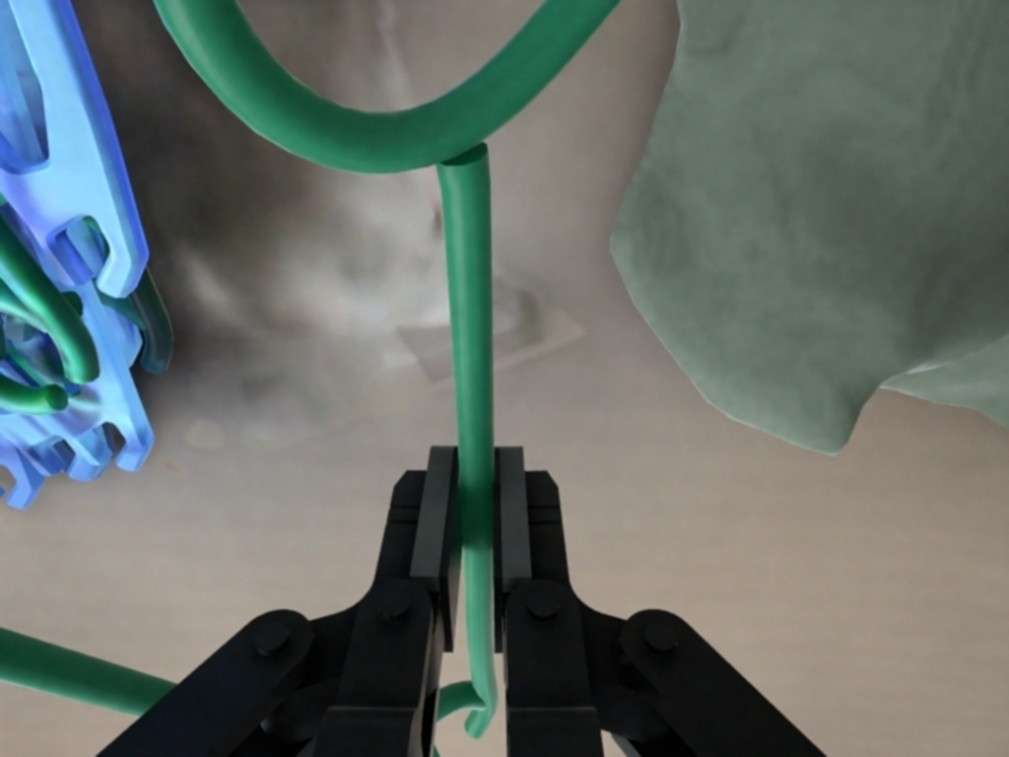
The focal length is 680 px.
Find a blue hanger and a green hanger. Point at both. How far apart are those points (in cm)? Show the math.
Blue hanger: at (54, 47), depth ≈ 13.5 cm
Green hanger: at (52, 313), depth ≈ 16.9 cm
Gap across the image ≈ 5.4 cm
Depth gap = 16.9 − 13.5 = 3.4 cm
Straight-line distance = √(gap across the image² + depth gap²) = √(5.4² + 3.4²) = 6.4 cm
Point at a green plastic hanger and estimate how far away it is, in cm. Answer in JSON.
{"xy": [224, 55], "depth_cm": 6.9}
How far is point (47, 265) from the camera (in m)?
0.189
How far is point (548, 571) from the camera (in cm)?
12.3
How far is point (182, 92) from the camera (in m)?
0.195
